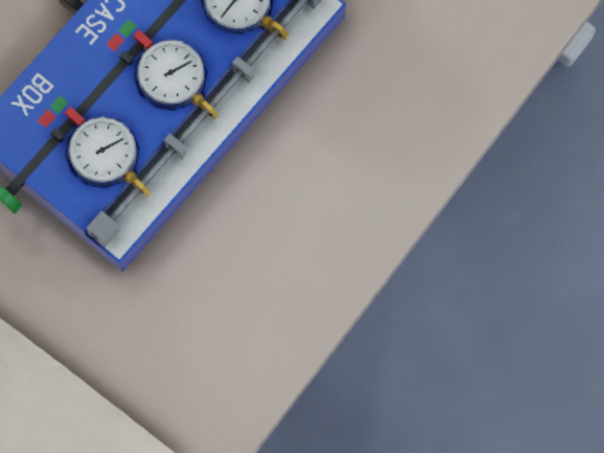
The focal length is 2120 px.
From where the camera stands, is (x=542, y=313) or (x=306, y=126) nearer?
(x=306, y=126)

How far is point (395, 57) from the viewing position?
152.0cm

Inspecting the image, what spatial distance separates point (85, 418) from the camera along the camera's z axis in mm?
1428

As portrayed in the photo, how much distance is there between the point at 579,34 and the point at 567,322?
325 millimetres

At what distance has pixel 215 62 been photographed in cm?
147.1

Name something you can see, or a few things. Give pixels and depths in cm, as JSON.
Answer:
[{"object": "round white dial", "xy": [103, 152], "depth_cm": 145.0}, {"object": "rod", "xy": [164, 159], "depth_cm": 145.5}]

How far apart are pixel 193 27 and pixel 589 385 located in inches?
40.59

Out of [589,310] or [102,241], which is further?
[589,310]

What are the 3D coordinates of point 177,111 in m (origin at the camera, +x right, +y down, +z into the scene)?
(-0.086, -0.080, 1.463)

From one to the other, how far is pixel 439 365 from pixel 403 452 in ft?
0.345

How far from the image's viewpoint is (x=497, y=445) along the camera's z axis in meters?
2.357

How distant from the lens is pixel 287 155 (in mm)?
1503

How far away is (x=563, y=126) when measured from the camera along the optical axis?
243.9cm

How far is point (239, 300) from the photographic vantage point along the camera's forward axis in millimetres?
1480

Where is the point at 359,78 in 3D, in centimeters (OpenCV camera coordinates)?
(4.2, -10.6, 151.6)

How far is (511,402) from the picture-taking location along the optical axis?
7.769ft

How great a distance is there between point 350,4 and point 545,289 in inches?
36.63

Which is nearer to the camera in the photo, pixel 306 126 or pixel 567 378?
pixel 306 126
